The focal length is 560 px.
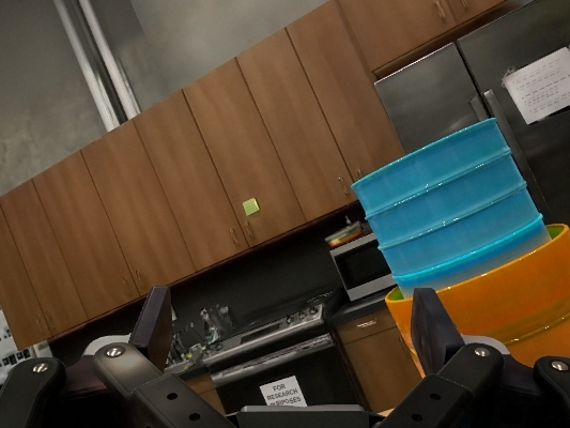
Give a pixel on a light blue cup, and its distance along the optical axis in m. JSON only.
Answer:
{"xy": [441, 166], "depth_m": 0.236}

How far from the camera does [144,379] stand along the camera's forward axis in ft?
0.465

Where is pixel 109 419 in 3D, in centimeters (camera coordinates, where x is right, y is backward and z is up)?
(-4.7, -15.1, -5.5)

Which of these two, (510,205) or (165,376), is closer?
(165,376)

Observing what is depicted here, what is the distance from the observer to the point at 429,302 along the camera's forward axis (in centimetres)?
18.5

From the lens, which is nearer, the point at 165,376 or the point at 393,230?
the point at 165,376

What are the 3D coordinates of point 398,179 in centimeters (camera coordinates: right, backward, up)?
(4.8, -24.3, 1.5)

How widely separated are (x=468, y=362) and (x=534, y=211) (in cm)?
12.1

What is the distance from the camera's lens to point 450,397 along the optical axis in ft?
0.432

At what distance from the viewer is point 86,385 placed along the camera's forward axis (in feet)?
0.484

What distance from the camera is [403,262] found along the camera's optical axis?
254 millimetres

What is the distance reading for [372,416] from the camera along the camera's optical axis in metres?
0.135

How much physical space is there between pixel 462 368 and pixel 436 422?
0.028 metres

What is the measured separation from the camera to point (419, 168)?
0.238 m

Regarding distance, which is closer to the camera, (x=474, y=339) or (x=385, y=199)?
(x=474, y=339)

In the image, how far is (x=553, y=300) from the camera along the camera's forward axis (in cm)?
22.4

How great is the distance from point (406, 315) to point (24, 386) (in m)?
0.161

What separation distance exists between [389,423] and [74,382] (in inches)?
3.25
